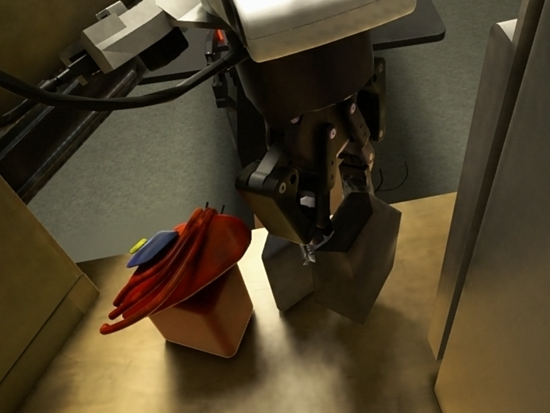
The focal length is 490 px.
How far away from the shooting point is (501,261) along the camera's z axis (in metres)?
0.208

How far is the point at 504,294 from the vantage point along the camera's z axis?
212mm

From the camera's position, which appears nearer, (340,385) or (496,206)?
(496,206)

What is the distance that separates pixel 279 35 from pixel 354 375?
1.046 ft

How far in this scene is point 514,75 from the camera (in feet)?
0.546

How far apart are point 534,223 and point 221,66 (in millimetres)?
142

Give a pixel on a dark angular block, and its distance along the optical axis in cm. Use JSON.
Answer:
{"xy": [345, 269], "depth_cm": 28.9}

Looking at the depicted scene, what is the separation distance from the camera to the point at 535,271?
0.592 feet

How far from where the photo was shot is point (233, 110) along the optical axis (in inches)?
41.51

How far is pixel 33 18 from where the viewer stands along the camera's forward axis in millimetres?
389

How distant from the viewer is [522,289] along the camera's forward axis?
0.639ft

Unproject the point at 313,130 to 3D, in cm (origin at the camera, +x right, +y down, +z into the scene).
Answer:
(2.1, -4.2, 27.2)

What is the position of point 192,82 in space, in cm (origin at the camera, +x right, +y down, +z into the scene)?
(-3.5, -5.2, 20.6)

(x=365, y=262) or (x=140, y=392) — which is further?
(x=140, y=392)

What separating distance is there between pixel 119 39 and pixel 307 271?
0.258m

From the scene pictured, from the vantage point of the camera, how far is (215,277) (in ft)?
1.099

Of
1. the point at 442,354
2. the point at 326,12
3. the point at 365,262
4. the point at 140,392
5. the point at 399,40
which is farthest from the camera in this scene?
the point at 399,40
